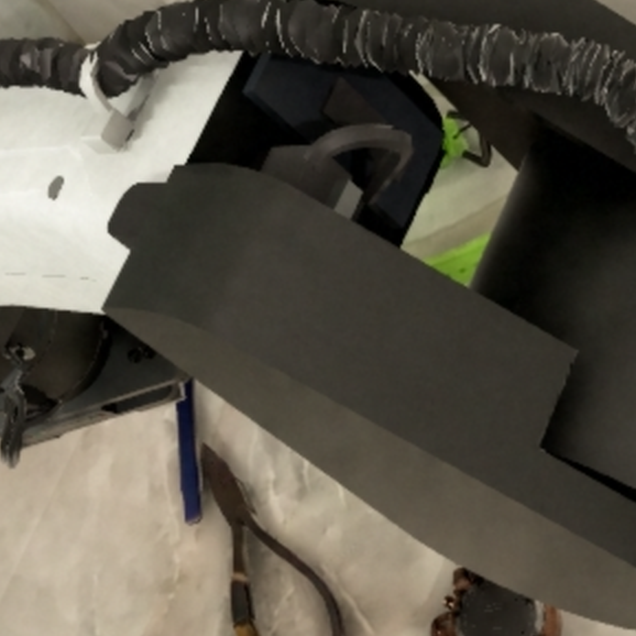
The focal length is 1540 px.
Measured from the camera, the cutting pliers located at (243, 621) are 63 cm away.
In camera coordinates, the surface at (498, 133) has a depth of 32 cm.
Of the surface at (368, 58) and the surface at (417, 610), the camera is farther from the surface at (417, 610).
The surface at (269, 141) and the cutting pliers located at (243, 621) sit about 38 cm from each other.
The 3D distance between the surface at (188, 161) and the surface at (527, 542) comes to 9 cm.
The camera's distance to the surface at (527, 542) comes out to 28 cm.
